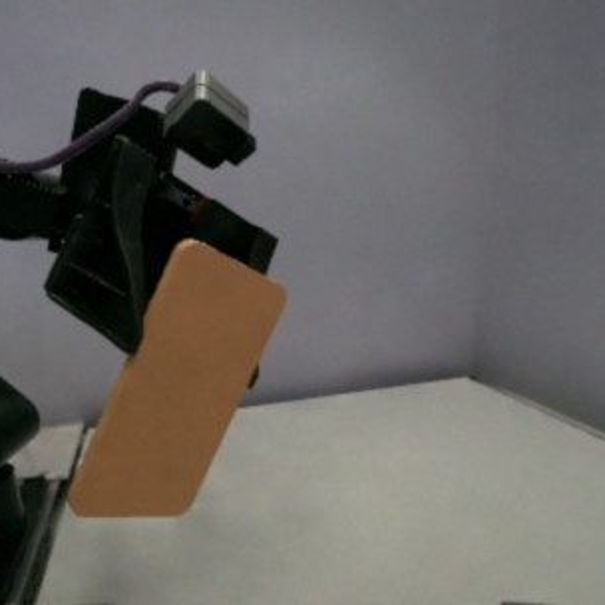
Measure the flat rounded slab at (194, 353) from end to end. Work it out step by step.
Real size ~ 15.9 cm
Opposite edges: (122, 517), (236, 261)
Apparent size = sqrt((236 - 122)**2 + (517 - 261)**2) = 280 px
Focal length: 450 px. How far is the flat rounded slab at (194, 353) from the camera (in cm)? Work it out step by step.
Distance from the camera = focal length * real size / apparent size = 450 * 15.9 / 280 = 25.6 cm
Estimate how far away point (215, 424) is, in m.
0.279
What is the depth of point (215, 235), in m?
0.318
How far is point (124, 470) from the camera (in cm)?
24.9
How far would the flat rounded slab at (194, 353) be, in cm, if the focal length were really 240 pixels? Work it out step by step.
Distance from the camera = focal length * real size / apparent size = 240 * 15.9 / 280 = 13.6 cm
